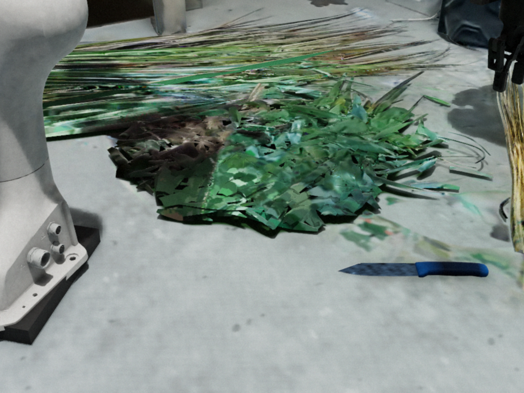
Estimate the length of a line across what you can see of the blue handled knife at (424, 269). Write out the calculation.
Actual span ≈ 19.9 cm
Opposite edges: (340, 269), (487, 269)
Span in pixels = 487 − 340 = 147 px
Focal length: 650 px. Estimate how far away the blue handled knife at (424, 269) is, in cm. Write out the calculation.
Distance = focal length × actual span ÷ span in pixels = 650 × 19.9 ÷ 147 = 88.0 cm
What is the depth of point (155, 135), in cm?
114.7
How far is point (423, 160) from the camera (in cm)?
110.2
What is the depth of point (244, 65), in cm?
140.0
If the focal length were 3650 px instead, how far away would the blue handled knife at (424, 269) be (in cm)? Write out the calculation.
Distance = focal length × actual span ÷ span in pixels = 3650 × 19.9 ÷ 147 = 494.1 cm
